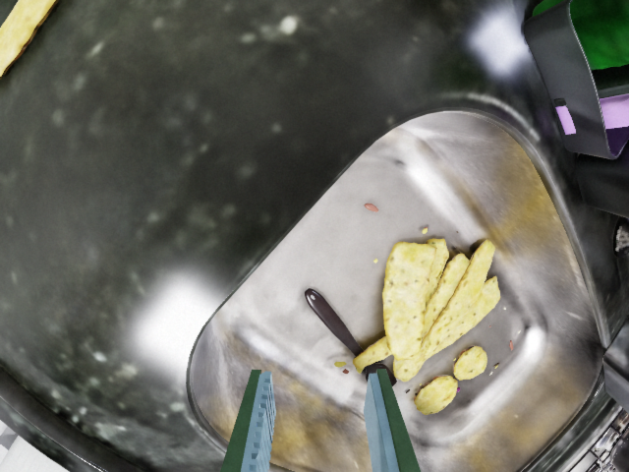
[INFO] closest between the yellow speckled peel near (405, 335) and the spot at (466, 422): yellow speckled peel near (405, 335)
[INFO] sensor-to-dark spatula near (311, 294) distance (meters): 0.35
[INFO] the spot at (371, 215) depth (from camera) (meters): 0.35
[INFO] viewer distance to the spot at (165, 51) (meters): 0.13
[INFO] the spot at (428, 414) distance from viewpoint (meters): 0.46
